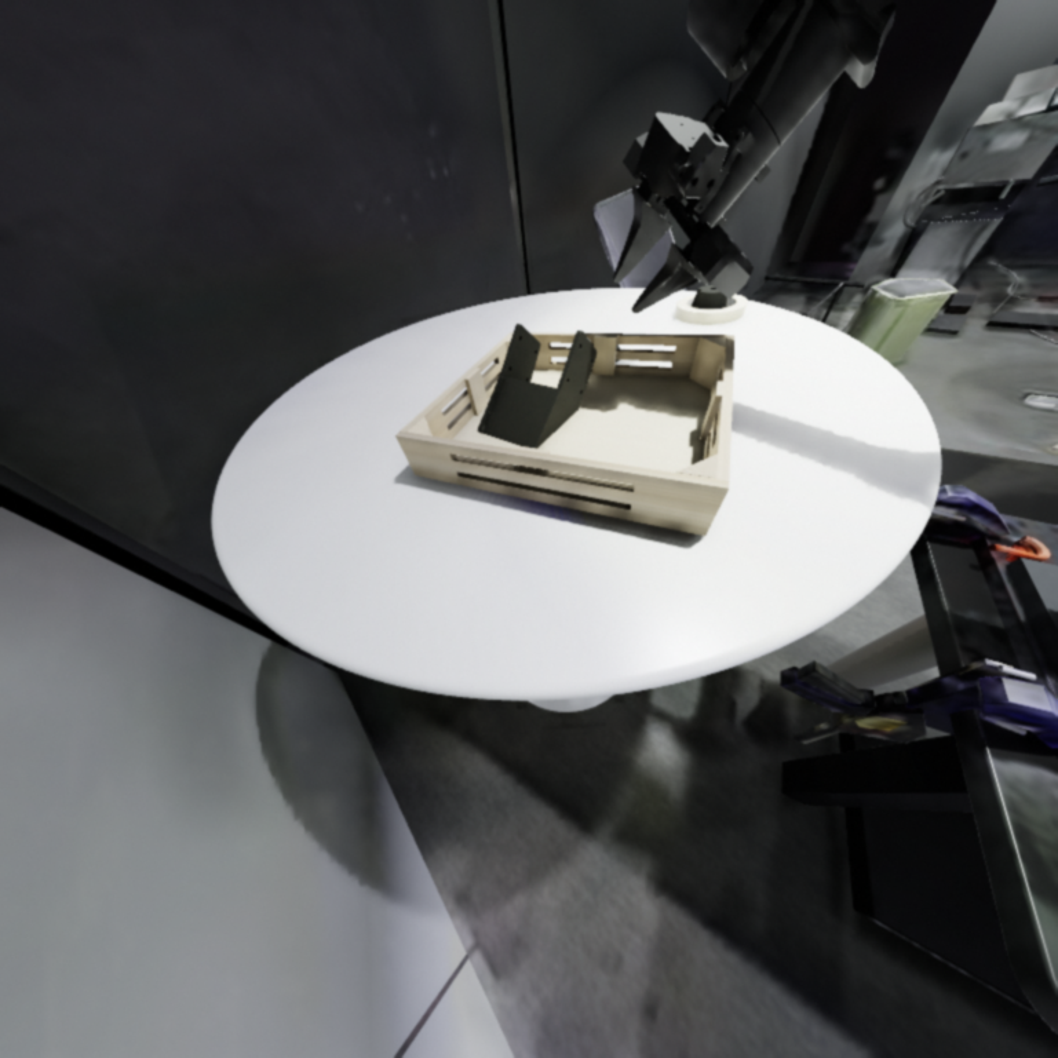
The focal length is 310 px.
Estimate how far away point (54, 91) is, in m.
0.49
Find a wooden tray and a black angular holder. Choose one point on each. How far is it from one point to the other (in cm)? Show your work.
Wooden tray: pixel (635, 438), depth ≈ 34.2 cm
Black angular holder: pixel (522, 409), depth ≈ 36.2 cm
Difference in the image plane ≈ 13.2 cm
Depth difference = 36.2 − 34.2 = 2.0 cm
Total distance = √(difference in the image plane² + depth difference²) = √(13.2² + 2.0²) = 13.4 cm
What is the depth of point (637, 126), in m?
1.27
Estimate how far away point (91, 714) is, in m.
0.45
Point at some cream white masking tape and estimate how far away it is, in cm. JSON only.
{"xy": [699, 316], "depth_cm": 52.2}
